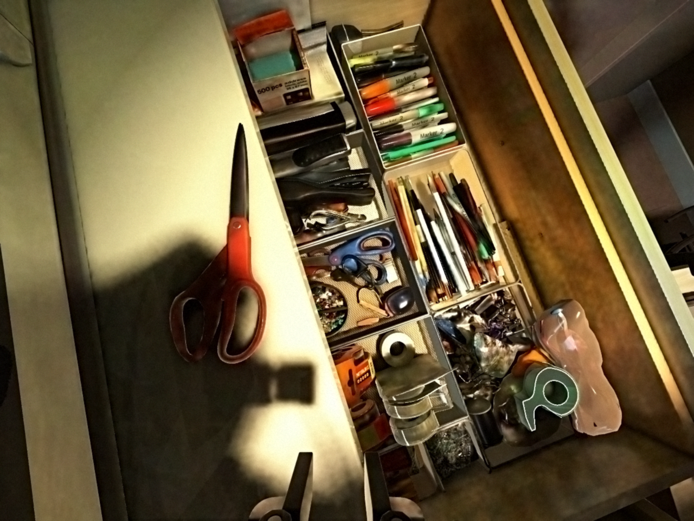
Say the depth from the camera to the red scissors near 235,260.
20.9 cm
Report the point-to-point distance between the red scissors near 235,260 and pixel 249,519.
16.1 cm
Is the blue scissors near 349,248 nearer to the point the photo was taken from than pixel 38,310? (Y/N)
N
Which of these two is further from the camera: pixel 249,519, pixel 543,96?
pixel 543,96
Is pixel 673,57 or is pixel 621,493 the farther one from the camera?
pixel 673,57
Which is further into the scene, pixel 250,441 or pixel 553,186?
pixel 553,186
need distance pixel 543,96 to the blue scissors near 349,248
32.4 cm
